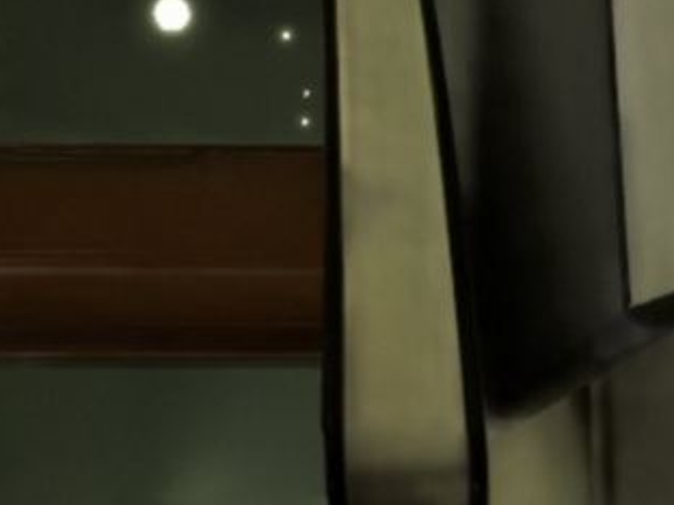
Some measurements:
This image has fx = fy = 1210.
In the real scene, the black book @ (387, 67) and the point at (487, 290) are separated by 7 cm, point to point.
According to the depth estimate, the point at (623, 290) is 12 cm from the camera.
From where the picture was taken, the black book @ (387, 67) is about 17 cm away.
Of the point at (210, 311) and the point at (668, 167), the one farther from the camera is the point at (210, 311).
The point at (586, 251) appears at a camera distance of 14 cm.
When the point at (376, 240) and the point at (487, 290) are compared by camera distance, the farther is the point at (487, 290).
